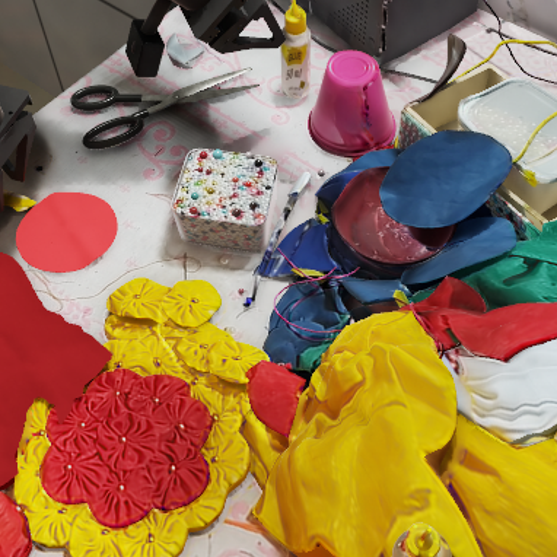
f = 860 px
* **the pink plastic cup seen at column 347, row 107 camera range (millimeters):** 865
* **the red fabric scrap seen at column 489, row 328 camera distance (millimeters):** 675
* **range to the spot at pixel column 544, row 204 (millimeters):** 830
